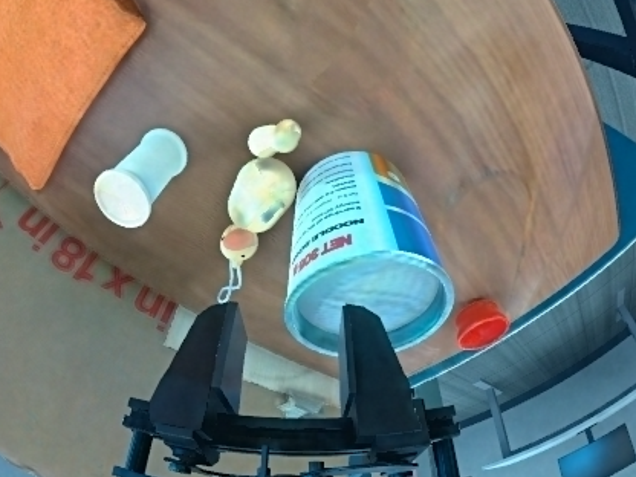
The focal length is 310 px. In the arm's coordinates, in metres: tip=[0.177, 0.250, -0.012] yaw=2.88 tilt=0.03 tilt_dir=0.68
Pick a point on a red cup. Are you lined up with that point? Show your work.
Red cup: at (479, 330)
Going straight down, the gripper lands at: (292, 307)
Error right in the image ≈ 0.157 m
Error up in the image ≈ -0.128 m
Image right, in the arm's axes = (cos(yaw), sin(yaw)) = (cos(2.88), sin(2.88)) = (-0.966, 0.259)
Image up, in the arm's axes = (-sin(yaw), cos(yaw)) = (-0.259, -0.966)
Move = error right × image right + error up × image up = 0.157 × (-0.966, 0.259) + (-0.128) × (-0.259, -0.966) = (-0.119, 0.164) m
Goal = tip + move = (0.177, 0.250) + (-0.119, 0.164) = (0.058, 0.414) m
Length of the move = √((-0.119)² + 0.164²) = 0.203 m
Lined up (within 0.02 m)? 0.203 ≥ 0.02, so no
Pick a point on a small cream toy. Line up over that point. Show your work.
Small cream toy: at (265, 184)
Going straight down, the gripper lands at: (292, 307)
Error right in the image ≈ -0.015 m
Error up in the image ≈ 0.024 m
Image right, in the arm's axes = (cos(yaw), sin(yaw)) = (cos(2.88), sin(2.88)) = (-0.966, 0.259)
Image up, in the arm's axes = (-sin(yaw), cos(yaw)) = (-0.259, -0.966)
Move = error right × image right + error up × image up = -0.015 × (-0.966, 0.259) + 0.024 × (-0.259, -0.966) = (0.008, -0.027) m
Goal = tip + move = (0.177, 0.250) + (0.008, -0.027) = (0.185, 0.223) m
Length of the move = √(0.008² + (-0.027)²) = 0.028 m
Already lined up (within 0.02 m)? 0.028 ≥ 0.02, so no
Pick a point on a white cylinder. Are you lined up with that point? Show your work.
White cylinder: at (139, 170)
Going straight down, the gripper lands at: (292, 307)
Error right in the image ≈ -0.068 m
Error up in the image ≈ 0.040 m
Image right, in the arm's axes = (cos(yaw), sin(yaw)) = (cos(2.88), sin(2.88)) = (-0.966, 0.259)
Image up, in the arm's axes = (-sin(yaw), cos(yaw)) = (-0.259, -0.966)
Move = error right × image right + error up × image up = -0.068 × (-0.966, 0.259) + 0.040 × (-0.259, -0.966) = (0.055, -0.056) m
Goal = tip + move = (0.177, 0.250) + (0.055, -0.056) = (0.232, 0.194) m
Length of the move = √(0.055² + (-0.056)²) = 0.078 m
Lined up (within 0.02 m)? 0.078 ≥ 0.02, so no
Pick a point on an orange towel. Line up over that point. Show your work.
Orange towel: at (55, 63)
Going straight down, the gripper lands at: (292, 307)
Error right in the image ≈ -0.133 m
Error up in the image ≈ 0.094 m
Image right, in the arm's axes = (cos(yaw), sin(yaw)) = (cos(2.88), sin(2.88)) = (-0.966, 0.259)
Image up, in the arm's axes = (-sin(yaw), cos(yaw)) = (-0.259, -0.966)
Move = error right × image right + error up × image up = -0.133 × (-0.966, 0.259) + 0.094 × (-0.259, -0.966) = (0.104, -0.125) m
Goal = tip + move = (0.177, 0.250) + (0.104, -0.125) = (0.281, 0.125) m
Length of the move = √(0.104² + (-0.125)²) = 0.163 m
Already lined up (within 0.02 m)? 0.163 ≥ 0.02, so no
